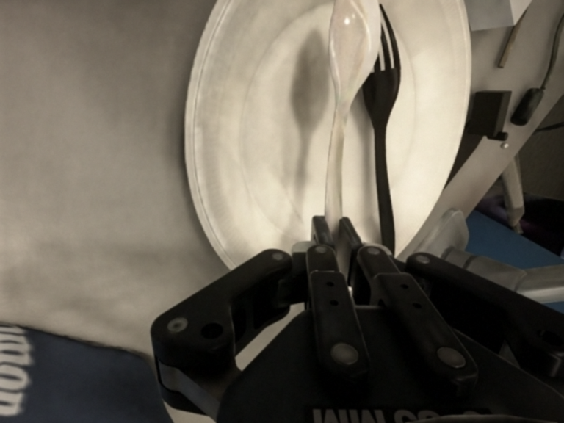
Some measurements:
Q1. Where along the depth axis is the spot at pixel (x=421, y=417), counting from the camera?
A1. about 65mm

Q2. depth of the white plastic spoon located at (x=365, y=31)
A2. about 133mm

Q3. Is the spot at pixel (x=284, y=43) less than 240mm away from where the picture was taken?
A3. yes

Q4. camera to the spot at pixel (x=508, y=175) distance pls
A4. about 615mm

